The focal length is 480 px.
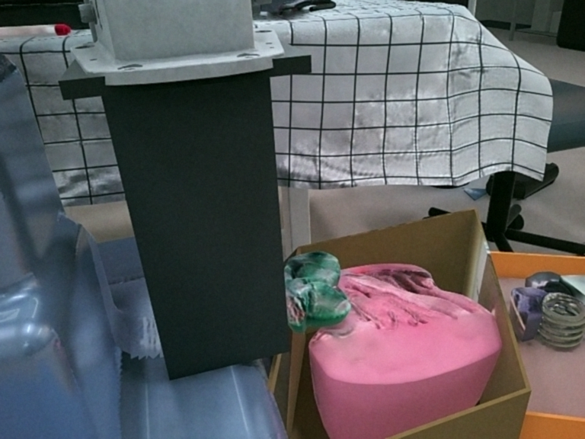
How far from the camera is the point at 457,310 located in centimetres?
69.8

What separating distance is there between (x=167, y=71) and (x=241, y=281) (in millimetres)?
250

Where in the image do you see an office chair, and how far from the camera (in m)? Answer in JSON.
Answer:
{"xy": [503, 185], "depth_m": 1.187}

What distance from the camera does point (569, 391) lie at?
25.85 inches

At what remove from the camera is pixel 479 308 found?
2.344 feet

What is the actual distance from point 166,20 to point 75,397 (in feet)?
0.94

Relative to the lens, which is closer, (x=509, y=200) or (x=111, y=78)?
(x=111, y=78)

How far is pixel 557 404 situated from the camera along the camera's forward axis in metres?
0.64

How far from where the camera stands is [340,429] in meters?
0.64

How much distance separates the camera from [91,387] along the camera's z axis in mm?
406

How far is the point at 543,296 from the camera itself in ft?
2.44

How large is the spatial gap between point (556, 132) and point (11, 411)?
3.164 feet

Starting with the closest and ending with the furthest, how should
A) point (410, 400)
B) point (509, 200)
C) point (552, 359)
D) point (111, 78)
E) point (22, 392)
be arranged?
point (111, 78)
point (22, 392)
point (410, 400)
point (552, 359)
point (509, 200)

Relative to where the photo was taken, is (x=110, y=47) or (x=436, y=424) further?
(x=436, y=424)

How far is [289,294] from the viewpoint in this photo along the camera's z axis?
0.68 metres

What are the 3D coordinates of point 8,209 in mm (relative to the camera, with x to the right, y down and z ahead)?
(-202, -7, 338)

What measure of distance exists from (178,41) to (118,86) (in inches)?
1.99

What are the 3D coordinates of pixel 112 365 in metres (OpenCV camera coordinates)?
(-0.193, 0.156, 0.510)
